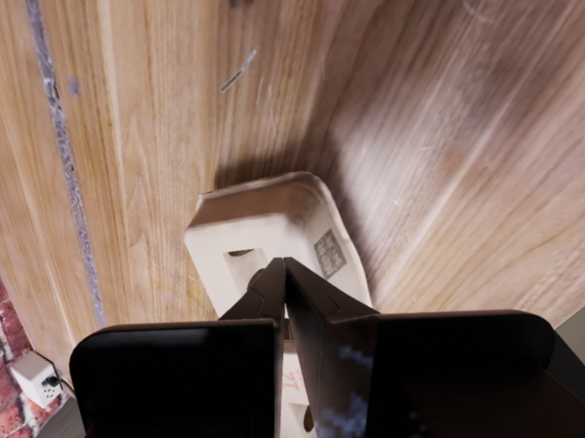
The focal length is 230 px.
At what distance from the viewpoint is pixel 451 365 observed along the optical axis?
4.0 centimetres

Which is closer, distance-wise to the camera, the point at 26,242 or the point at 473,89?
the point at 473,89

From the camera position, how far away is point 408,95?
0.142 meters

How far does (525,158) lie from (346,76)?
115 mm

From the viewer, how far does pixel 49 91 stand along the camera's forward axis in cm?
20.1

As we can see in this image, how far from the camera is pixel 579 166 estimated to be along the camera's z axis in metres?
0.142

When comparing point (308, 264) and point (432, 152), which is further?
point (432, 152)

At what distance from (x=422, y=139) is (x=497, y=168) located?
1.83 inches

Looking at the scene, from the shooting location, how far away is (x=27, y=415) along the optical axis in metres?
0.623

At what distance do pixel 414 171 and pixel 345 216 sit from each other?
5.7 cm

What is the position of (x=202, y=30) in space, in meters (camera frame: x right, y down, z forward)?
(-0.065, -0.136, 0.148)

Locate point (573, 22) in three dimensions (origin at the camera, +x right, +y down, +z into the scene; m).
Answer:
(0.133, -0.095, 0.115)

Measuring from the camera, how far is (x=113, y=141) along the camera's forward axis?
21.0 cm

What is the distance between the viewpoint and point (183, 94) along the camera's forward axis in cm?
17.3

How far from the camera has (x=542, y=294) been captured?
182 mm

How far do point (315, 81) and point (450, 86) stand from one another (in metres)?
0.078

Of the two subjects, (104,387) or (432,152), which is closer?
(104,387)
